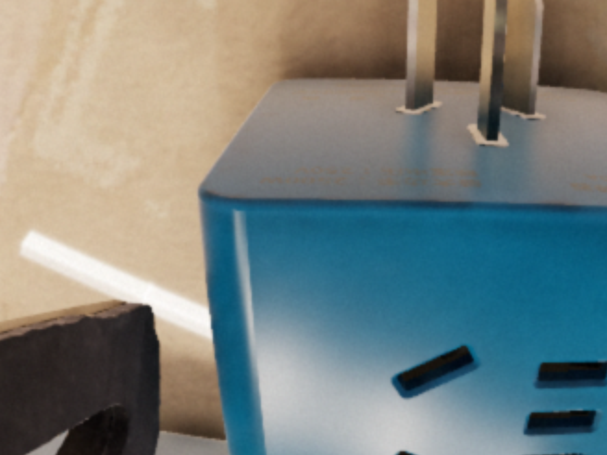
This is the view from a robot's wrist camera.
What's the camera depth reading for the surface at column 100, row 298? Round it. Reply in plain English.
It's 0.13 metres away.

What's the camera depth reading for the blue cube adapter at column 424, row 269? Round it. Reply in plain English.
It's 0.05 metres away.

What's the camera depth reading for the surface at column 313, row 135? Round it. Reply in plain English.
It's 0.07 metres away.

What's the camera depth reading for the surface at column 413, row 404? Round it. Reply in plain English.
It's 0.06 metres away.

